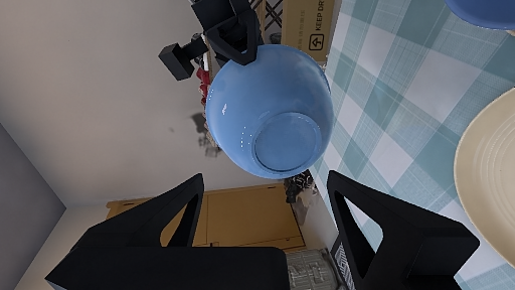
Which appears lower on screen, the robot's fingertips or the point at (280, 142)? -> the robot's fingertips
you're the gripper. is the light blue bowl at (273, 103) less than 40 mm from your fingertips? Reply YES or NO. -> NO
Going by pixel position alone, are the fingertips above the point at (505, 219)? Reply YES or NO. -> YES
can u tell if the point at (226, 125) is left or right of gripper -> left
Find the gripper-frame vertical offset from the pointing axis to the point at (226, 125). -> up: 7 mm
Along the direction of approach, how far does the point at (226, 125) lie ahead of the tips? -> around 77 mm
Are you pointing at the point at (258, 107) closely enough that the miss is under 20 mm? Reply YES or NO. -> NO
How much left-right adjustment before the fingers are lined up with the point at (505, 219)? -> right: 261 mm
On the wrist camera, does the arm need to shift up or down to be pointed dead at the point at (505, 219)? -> down
